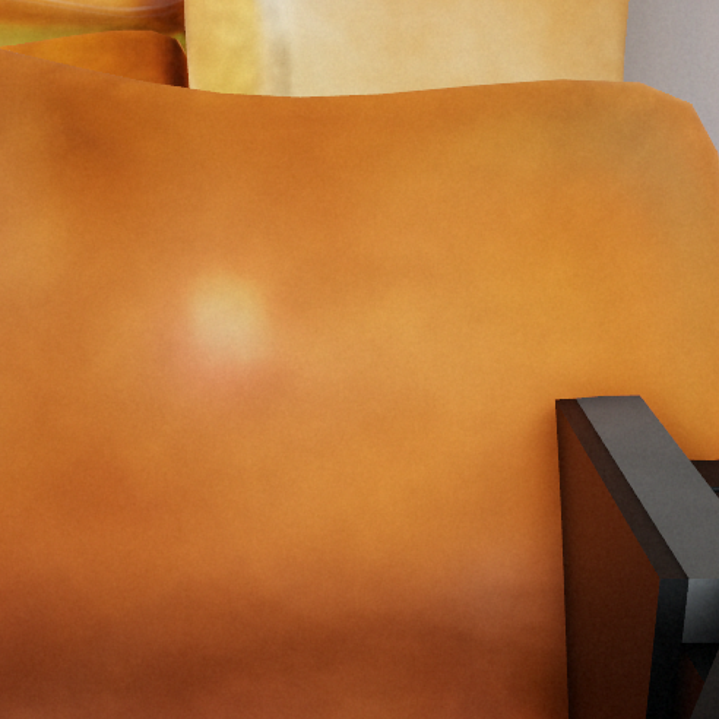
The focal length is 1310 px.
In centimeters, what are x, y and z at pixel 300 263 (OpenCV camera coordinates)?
(-0.5, -0.7, 10.1)

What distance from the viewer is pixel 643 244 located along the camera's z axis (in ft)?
0.339

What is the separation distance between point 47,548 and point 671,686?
0.147ft

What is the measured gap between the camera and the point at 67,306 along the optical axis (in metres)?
0.099

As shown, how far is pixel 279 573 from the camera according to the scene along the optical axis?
9.5 cm

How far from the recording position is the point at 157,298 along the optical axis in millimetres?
100

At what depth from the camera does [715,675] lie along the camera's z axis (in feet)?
0.205

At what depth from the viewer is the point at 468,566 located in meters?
0.096

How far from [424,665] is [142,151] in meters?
0.045

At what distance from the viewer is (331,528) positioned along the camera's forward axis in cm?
9.6

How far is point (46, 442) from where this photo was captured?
9.6 cm

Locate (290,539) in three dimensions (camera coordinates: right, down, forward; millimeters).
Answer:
(-5, 13, 96)

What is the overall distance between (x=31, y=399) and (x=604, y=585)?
44 mm

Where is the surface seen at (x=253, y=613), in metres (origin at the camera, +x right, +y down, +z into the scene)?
(-0.008, 0.018, 0.095)

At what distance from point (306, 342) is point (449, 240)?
1.4 centimetres

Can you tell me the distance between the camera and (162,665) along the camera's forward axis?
94mm
